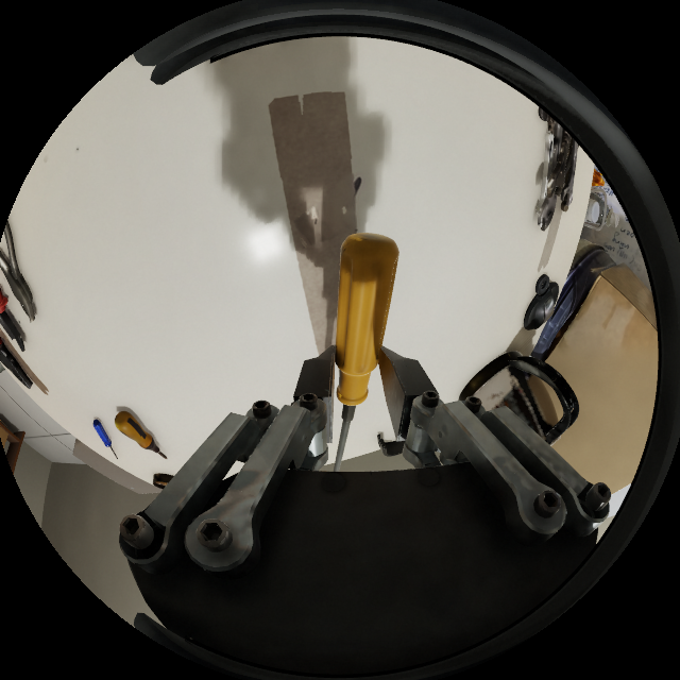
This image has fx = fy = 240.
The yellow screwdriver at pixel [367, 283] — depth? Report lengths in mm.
Judging by eye, the yellow screwdriver at pixel [367, 283] is 91 millimeters from the camera.
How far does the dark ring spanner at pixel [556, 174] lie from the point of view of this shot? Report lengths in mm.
Looking through the camera, the dark ring spanner at pixel [556, 174] is about 122 millimeters away.
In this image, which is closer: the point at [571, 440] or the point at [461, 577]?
In the depth comparison of the point at [571, 440] and the point at [461, 577], the closer one is the point at [461, 577].
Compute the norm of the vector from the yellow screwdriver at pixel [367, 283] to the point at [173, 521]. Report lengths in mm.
As the crow flies, the yellow screwdriver at pixel [367, 283] to the point at [173, 521] is 91 millimeters.
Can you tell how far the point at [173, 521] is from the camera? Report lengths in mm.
The estimated depth of the point at [173, 521] from the camera is 24 millimeters.
